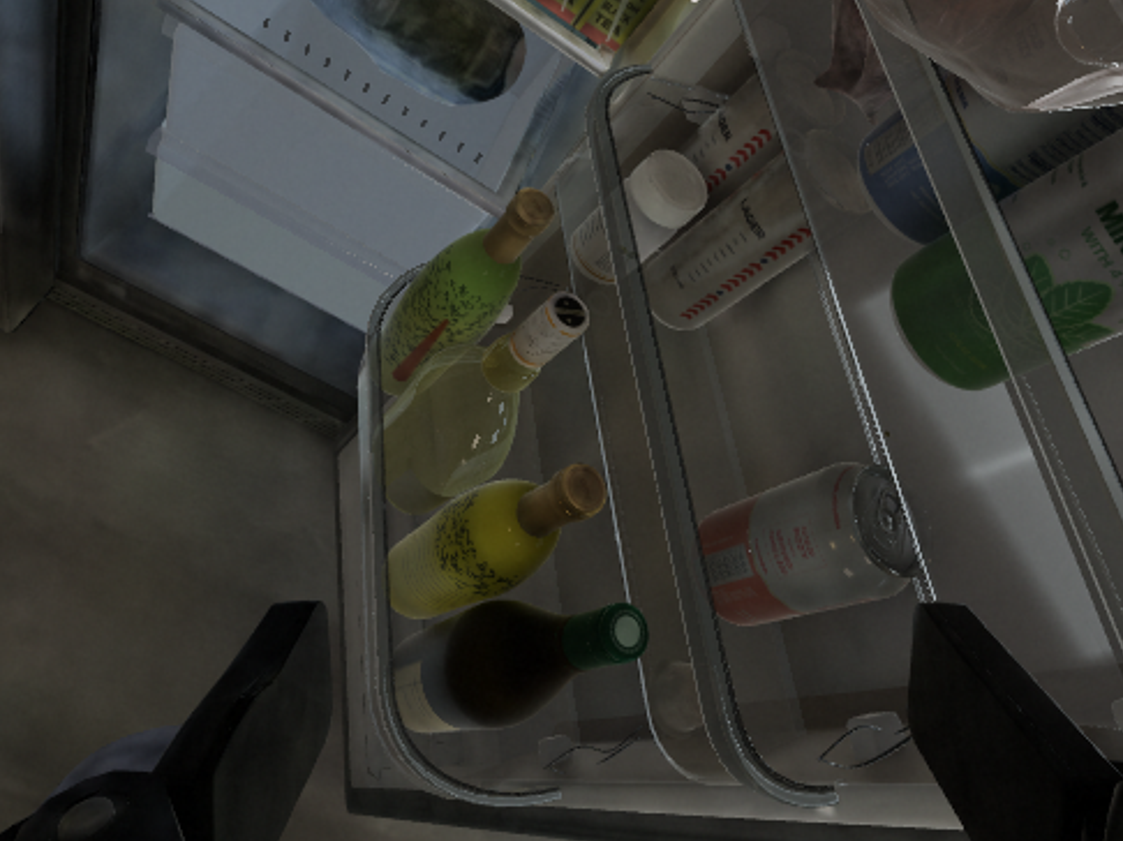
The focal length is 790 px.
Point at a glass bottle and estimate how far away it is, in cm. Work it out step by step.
Pixel: (456, 444)
Endpoints: (432, 357), (515, 425)
Size in the image = sqrt((515 - 432)^2 + (425 - 357)^2) = 107 px
Real size: about 7.9 cm
Depth = focal length * real size / size in the image = 790 * 7.9 / 107 = 58.3 cm
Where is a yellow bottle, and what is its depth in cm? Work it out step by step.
Pixel: (442, 562)
Endpoints: (470, 489), (518, 584)
Size in the image = sqrt((518 - 470)^2 + (584 - 489)^2) = 106 px
Real size: about 6.5 cm
Depth = focal length * real size / size in the image = 790 * 6.5 / 106 = 48.4 cm
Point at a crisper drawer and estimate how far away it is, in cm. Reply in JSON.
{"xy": [329, 176], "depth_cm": 96.1}
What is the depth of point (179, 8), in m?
0.792
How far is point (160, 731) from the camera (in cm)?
9.6
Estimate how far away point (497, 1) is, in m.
0.793
